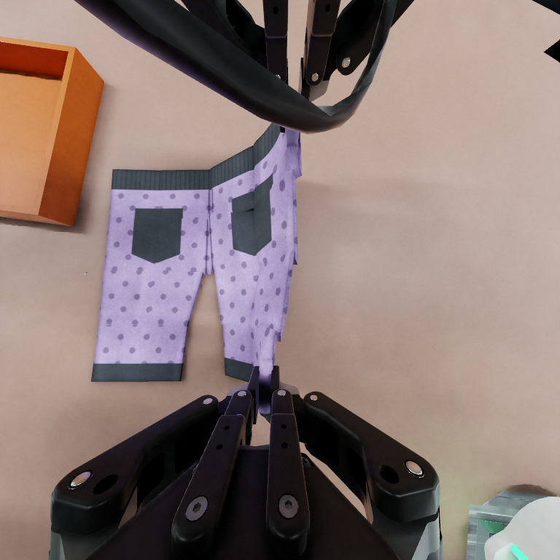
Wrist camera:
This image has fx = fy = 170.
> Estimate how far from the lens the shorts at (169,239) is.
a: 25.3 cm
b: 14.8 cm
a
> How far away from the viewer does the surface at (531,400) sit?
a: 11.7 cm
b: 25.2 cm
b
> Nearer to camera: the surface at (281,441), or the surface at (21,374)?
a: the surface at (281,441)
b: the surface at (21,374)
a
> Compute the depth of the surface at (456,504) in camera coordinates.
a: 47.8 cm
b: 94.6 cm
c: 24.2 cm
c
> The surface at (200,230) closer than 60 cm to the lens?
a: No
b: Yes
b
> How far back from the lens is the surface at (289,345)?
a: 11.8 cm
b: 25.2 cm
b
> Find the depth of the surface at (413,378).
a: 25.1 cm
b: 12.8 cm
a
